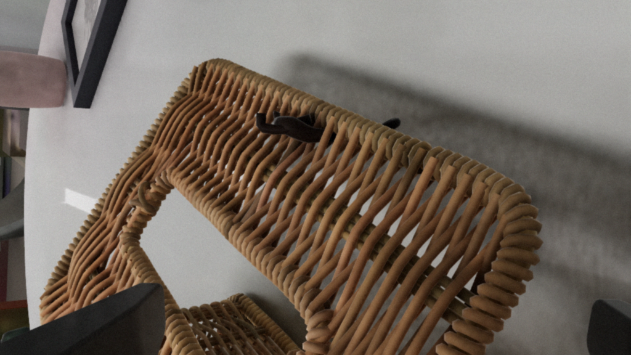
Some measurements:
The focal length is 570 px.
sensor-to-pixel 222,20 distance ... 31.8 centimetres
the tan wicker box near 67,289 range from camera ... 23.1 centimetres
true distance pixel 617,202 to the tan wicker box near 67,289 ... 20.1 centimetres
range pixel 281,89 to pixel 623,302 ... 12.4 centimetres
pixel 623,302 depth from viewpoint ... 10.3 centimetres
